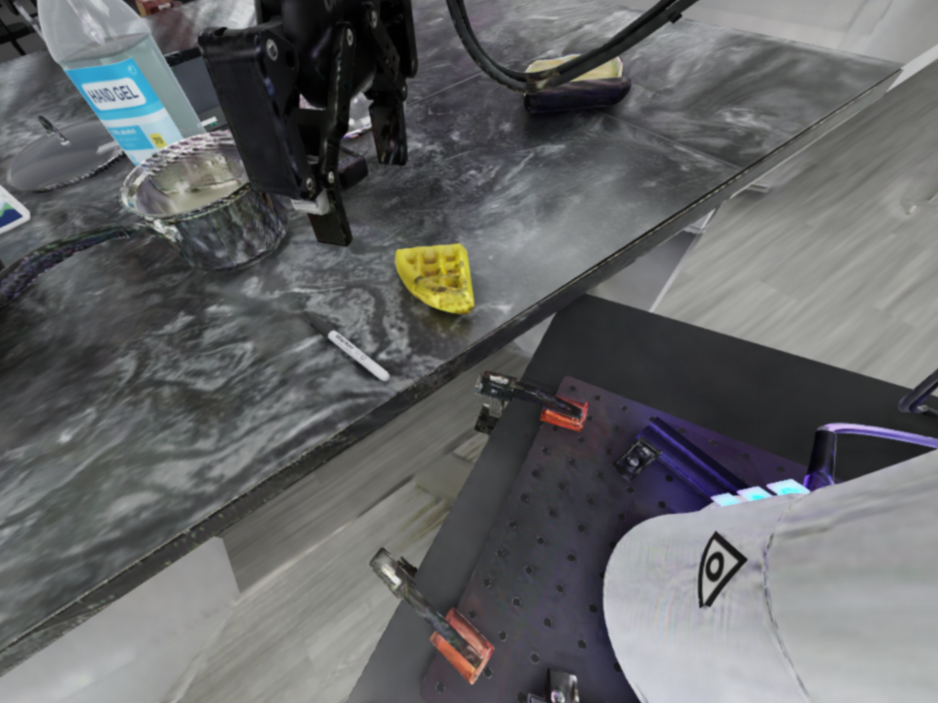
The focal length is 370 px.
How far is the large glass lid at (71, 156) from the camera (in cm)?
72.2
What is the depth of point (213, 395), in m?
0.377
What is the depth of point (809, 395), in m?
0.360
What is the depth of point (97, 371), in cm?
41.4
